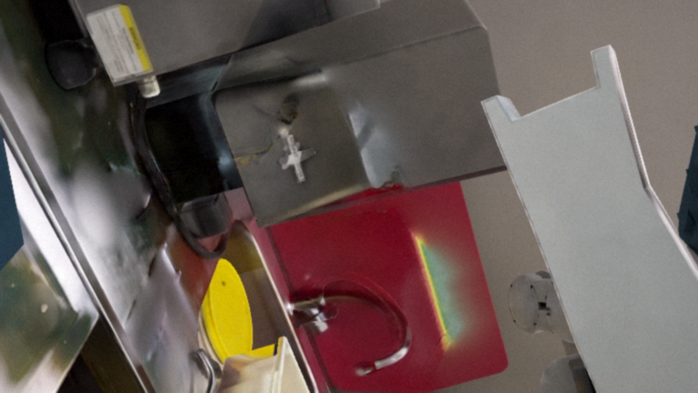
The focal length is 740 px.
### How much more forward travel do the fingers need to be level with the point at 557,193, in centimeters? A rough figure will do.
18 cm

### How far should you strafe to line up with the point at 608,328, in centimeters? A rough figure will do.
10 cm right

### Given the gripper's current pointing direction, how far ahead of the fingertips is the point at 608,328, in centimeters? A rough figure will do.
16 cm

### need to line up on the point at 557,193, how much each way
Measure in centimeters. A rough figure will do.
9 cm right, 8 cm down

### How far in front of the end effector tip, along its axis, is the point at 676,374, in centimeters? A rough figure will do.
14 cm

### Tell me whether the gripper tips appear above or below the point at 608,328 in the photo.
above

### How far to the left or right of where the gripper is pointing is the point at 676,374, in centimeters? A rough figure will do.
13 cm right

